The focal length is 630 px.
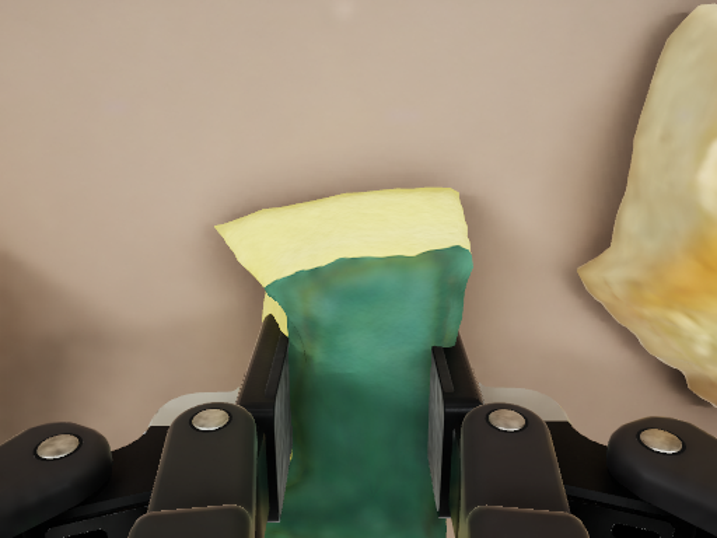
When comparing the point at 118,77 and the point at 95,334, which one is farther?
the point at 95,334

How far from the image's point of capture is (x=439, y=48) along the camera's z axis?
124 millimetres

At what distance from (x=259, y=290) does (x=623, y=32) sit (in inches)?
3.60

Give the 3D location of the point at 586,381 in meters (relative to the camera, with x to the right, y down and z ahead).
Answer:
(0.054, 0.027, 0.150)

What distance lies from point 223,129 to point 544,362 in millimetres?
89

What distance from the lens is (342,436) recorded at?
0.118 meters

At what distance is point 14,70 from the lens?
126 millimetres

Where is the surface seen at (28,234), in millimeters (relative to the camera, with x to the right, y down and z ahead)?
(-72, -7, 138)

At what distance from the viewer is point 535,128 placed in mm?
129

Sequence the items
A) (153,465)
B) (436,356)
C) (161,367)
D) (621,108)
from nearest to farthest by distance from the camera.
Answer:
(153,465) < (436,356) < (621,108) < (161,367)

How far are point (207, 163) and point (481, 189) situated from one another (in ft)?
0.189

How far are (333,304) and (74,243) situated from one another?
66mm

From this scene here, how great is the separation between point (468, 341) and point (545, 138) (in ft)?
0.158

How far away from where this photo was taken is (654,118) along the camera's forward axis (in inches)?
4.62

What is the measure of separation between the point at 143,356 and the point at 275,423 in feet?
0.212

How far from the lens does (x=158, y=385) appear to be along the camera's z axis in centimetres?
15.1

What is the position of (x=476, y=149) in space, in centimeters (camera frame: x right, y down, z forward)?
(2.4, -2.5, 13.1)

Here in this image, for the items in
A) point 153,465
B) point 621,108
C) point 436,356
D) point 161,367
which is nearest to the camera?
point 153,465

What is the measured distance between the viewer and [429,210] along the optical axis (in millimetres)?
117

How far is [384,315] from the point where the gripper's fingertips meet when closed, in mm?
25

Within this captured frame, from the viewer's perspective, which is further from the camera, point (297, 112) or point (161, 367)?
point (161, 367)

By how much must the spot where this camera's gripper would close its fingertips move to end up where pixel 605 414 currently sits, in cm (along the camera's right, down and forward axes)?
(6.0, 1.7, 2.0)

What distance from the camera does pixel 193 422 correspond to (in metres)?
0.085

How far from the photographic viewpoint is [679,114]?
111 mm

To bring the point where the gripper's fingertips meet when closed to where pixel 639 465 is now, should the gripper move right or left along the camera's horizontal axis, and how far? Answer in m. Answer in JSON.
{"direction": "right", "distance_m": 0.034}

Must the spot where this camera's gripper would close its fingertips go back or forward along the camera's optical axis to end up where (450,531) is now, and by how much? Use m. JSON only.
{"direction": "forward", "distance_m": 0.033}
